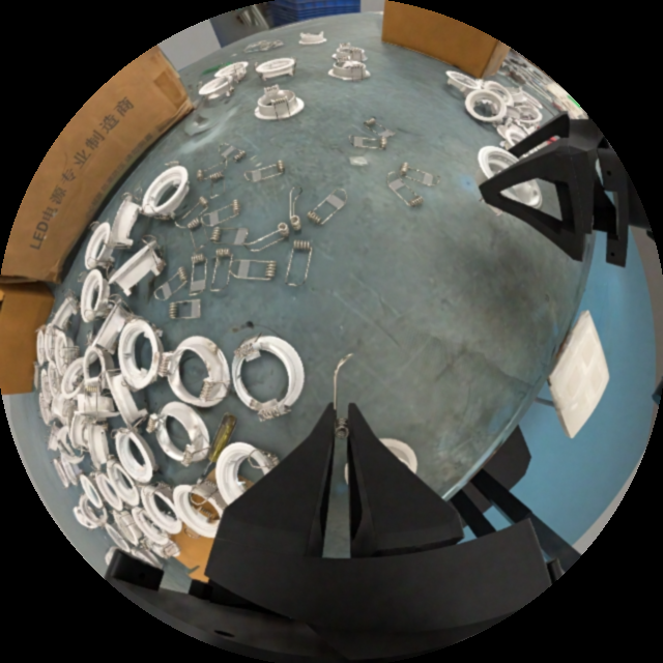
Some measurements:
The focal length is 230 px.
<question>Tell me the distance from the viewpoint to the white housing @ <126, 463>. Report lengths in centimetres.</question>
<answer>About 15.1 centimetres.</answer>
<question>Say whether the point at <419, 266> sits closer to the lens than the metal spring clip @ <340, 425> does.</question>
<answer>nope</answer>
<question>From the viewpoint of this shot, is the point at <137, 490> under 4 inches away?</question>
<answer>nope</answer>
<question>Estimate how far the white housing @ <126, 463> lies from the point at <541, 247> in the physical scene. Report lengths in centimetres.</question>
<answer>Around 51.6 centimetres, point to point.</answer>
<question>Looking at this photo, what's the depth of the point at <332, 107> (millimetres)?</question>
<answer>Approximately 190 millimetres.</answer>
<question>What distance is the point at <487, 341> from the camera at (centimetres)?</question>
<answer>The camera is 16.9 centimetres from the point at <487, 341>.</answer>
